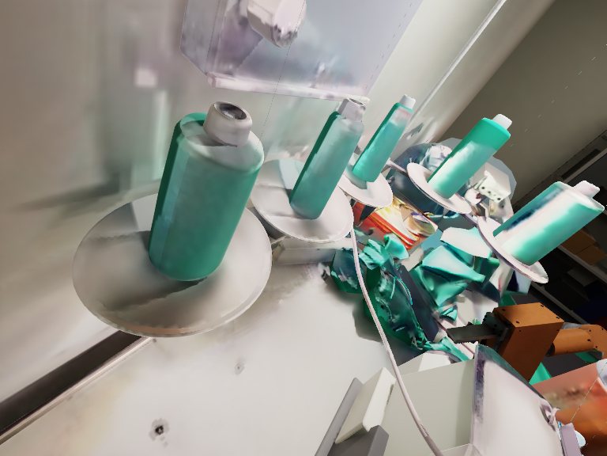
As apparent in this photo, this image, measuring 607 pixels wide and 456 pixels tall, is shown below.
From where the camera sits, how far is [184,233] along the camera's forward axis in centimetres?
14.8

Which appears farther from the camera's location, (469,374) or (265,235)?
(469,374)

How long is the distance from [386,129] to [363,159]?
4.8cm

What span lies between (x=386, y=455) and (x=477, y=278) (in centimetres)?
52.0

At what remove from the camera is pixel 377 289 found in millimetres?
507

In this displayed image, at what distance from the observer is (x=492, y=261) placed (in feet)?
2.811

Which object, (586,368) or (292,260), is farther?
(292,260)

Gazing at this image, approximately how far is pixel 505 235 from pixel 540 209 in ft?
0.174

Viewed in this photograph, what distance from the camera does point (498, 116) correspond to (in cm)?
37.9

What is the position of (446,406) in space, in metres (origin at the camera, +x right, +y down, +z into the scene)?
(0.147, 0.182, 0.279)

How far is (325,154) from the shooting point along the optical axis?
24.7cm

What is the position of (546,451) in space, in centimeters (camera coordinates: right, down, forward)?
(21.2, 19.5, 23.8)

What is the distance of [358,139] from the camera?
24.3 centimetres

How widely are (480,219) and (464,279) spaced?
0.349 m

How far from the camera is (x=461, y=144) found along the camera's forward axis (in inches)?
15.89

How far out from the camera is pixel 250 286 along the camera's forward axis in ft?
0.680

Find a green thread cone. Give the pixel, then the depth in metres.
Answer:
[182, 251], 0.158 metres

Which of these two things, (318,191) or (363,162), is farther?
(363,162)
